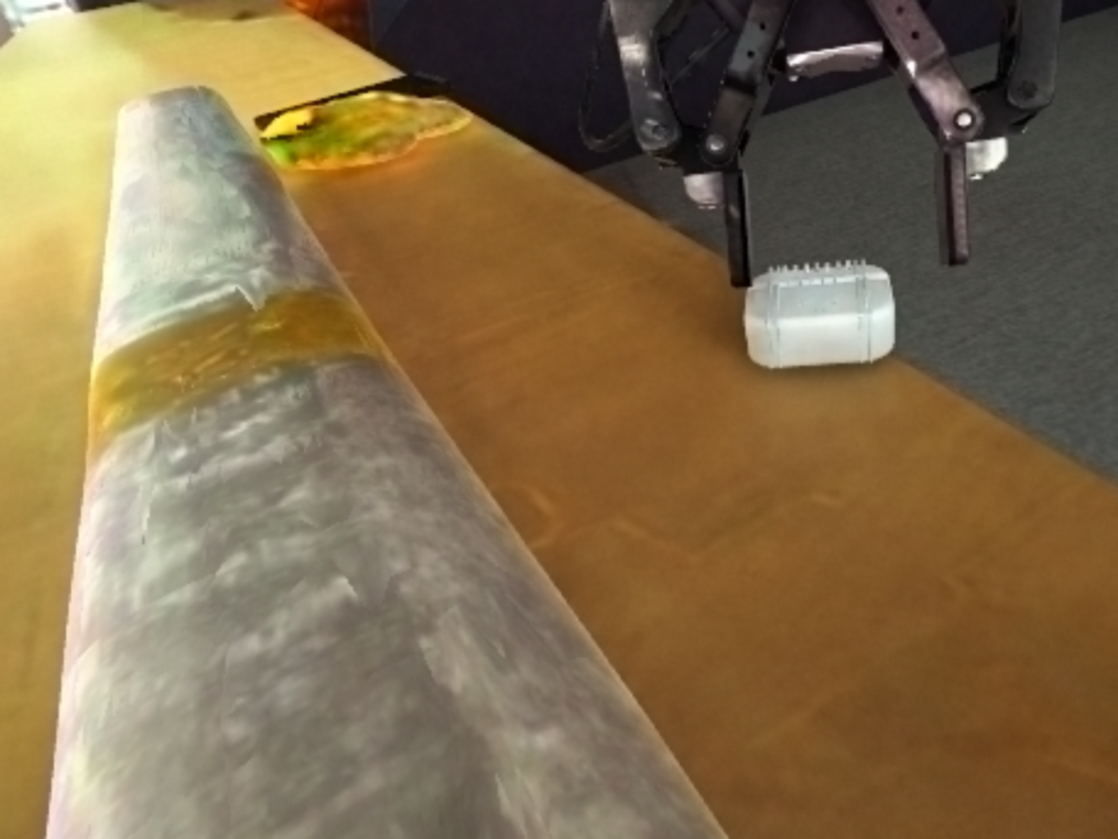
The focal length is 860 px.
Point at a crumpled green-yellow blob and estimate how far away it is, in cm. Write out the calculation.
Pixel: (378, 138)
Opposite edges: (267, 151), (460, 107)
Apparent size = sqrt((460 - 267)^2 + (151 - 107)^2) = 198 px
True size ≈ 13.1 cm
Distance = focal length * true size / apparent size = 860 * 13.1 / 198 = 56.9 cm
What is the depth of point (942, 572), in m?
0.20
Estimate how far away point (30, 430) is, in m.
0.32
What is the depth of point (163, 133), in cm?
42.9
